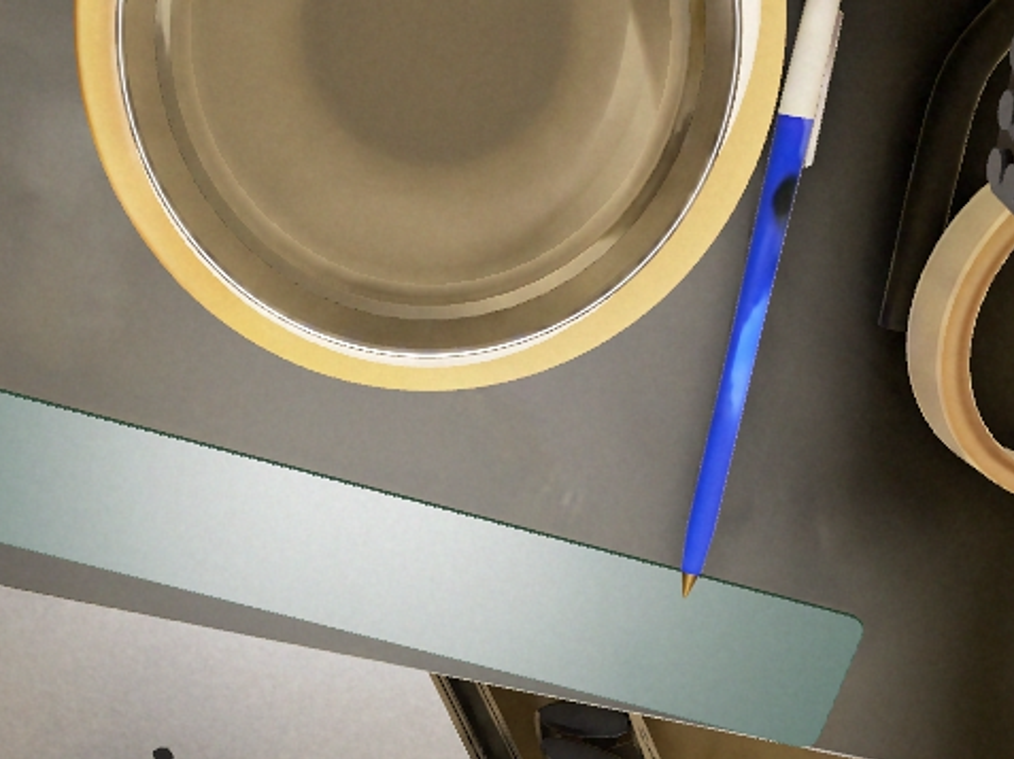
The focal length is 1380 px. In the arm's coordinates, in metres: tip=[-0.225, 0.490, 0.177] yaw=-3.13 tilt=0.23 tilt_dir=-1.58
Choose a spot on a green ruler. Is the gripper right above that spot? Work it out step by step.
Green ruler: at (560, 611)
Spot straight below the gripper: (443, 20)
Gap right in the image: about 0.030 m
Gap up in the image: about -0.155 m
Image right, in the arm's axes = (cos(yaw), sin(yaw)) = (cos(-3.13), sin(-3.13)) = (-1.000, -0.012)
Image up, in the arm's axes = (-sin(yaw), cos(yaw)) = (0.012, -1.000)
Move = gap right * image right + gap up * image up = 0.030 * (-1.000, -0.012) + (-0.155) * (0.012, -1.000) = (-0.032, 0.155) m
Goal = tip + move = (-0.225, 0.490) + (-0.032, 0.155) = (-0.257, 0.645) m
Length of the move = sqrt((-0.032)^2 + 0.155^2) = 0.158 m
Lined up (within 0.02 m)? 0.158 >= 0.02, so no
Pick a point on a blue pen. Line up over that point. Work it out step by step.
Blue pen: at (764, 258)
Spot straight below the gripper: (443, 20)
Gap right in the image: about 0.079 m
Gap up in the image: about -0.058 m
Image right, in the arm's axes = (cos(yaw), sin(yaw)) = (cos(-3.13), sin(-3.13)) = (-1.000, -0.012)
Image up, in the arm's axes = (-sin(yaw), cos(yaw)) = (0.012, -1.000)
Move = gap right * image right + gap up * image up = 0.079 * (-1.000, -0.012) + (-0.058) * (0.012, -1.000) = (-0.080, 0.057) m
Goal = tip + move = (-0.225, 0.490) + (-0.080, 0.057) = (-0.305, 0.547) m
Length of the move = sqrt((-0.080)^2 + 0.057^2) = 0.098 m
Lined up to begin with (within 0.02 m)? 0.098 >= 0.02, so no
